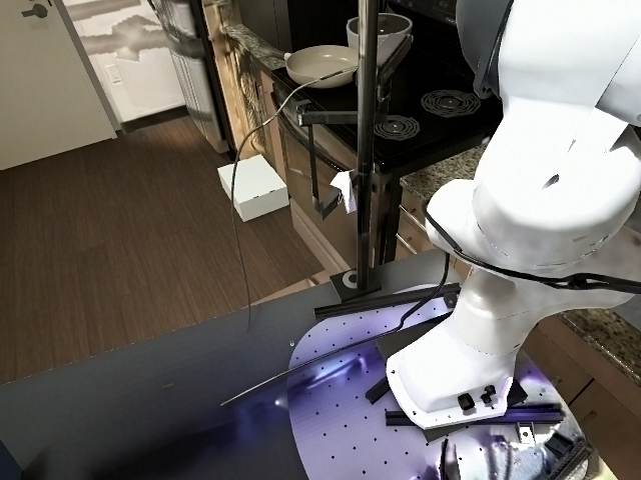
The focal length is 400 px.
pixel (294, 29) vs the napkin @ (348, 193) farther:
Pixel (294, 29)
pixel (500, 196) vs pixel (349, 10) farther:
Pixel (349, 10)
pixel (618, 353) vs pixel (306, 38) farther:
Pixel (306, 38)
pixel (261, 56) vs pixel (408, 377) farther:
Pixel (261, 56)
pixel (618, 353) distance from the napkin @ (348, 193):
0.60 meters
